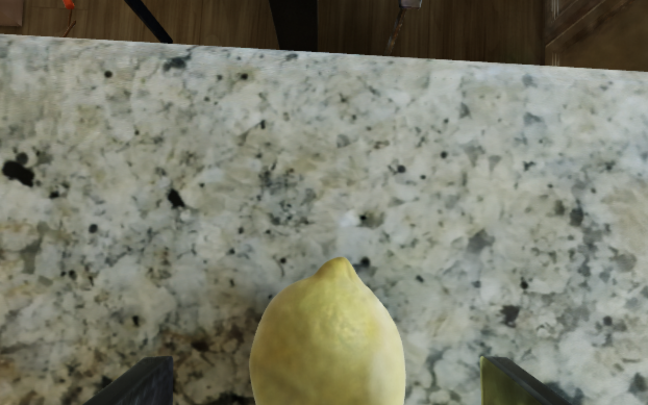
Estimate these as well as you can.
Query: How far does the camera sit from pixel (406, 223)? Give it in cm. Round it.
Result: Pixel (406, 223) sits about 16 cm away.
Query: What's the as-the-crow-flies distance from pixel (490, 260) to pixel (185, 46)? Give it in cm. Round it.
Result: They're about 18 cm apart.
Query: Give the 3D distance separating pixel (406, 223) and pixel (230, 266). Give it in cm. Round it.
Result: Approximately 9 cm.
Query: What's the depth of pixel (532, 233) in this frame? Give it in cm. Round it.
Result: I'd say 16 cm.
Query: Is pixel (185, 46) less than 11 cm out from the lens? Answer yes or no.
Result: No
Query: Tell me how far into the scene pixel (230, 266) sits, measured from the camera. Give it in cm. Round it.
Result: It's about 16 cm away.
